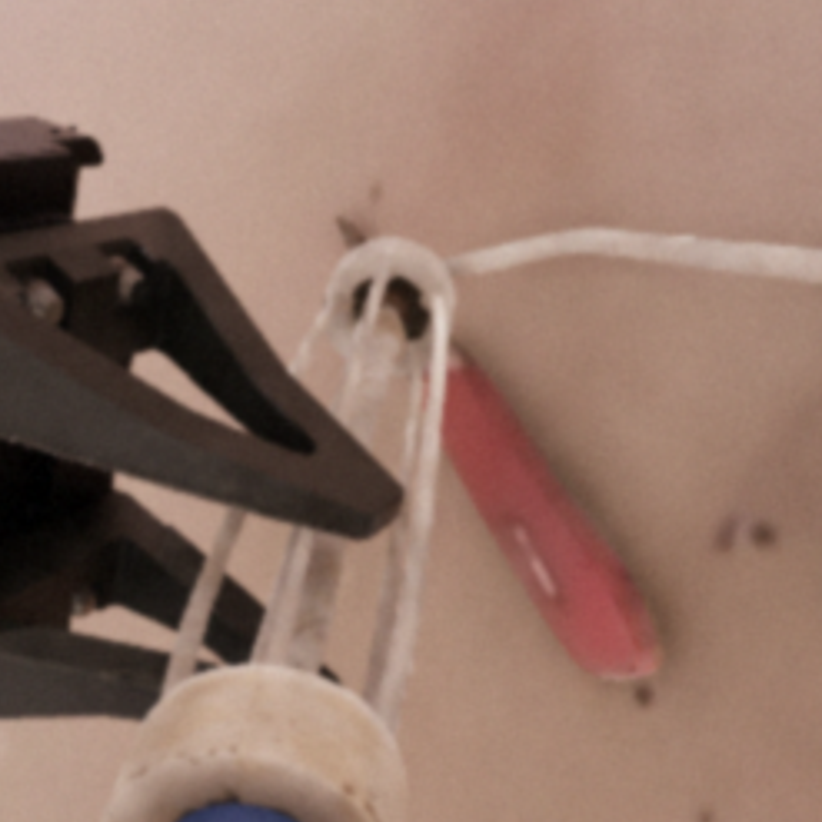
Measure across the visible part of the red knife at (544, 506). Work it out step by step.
Actual size ≈ 3.2 cm
Edges: (496, 539), (571, 489)
Size in the image = √((571 − 496)² + (539 − 489)²) = 90 px
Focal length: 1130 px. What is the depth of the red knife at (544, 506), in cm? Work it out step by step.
Depth = focal length × actual size ÷ size in the image = 1130 × 3.2 ÷ 90 = 40.2 cm
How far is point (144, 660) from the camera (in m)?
0.188
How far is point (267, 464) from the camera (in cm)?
16.7
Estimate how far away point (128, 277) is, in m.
0.192
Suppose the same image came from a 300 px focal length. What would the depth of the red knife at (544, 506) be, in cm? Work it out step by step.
Depth = focal length × actual size ÷ size in the image = 300 × 3.2 ÷ 90 = 10.7 cm
